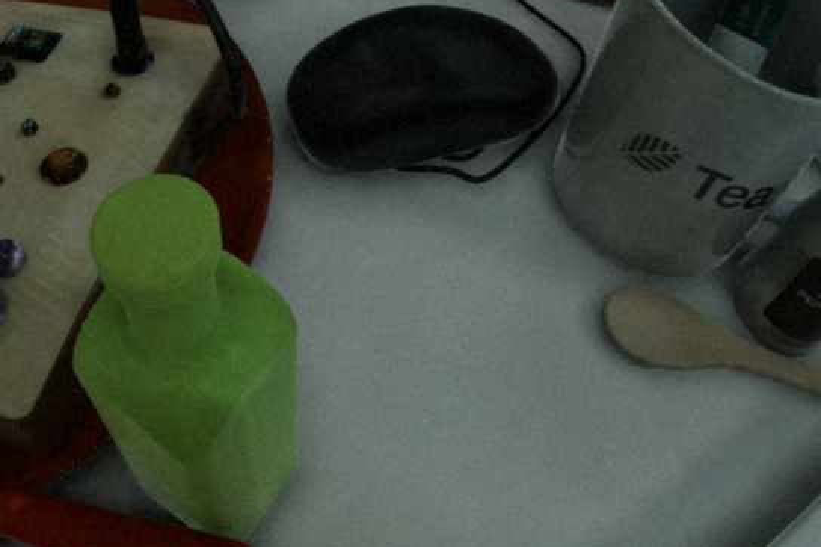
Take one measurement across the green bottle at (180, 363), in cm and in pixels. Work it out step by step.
Actual size ≈ 4.6 cm
Edge pixels: (98, 412), (285, 302)
Size in pixels = √((285 - 98)² + (412 - 302)²) = 217 px
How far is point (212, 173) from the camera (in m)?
0.257
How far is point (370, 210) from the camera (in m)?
0.268
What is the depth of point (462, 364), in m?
0.239
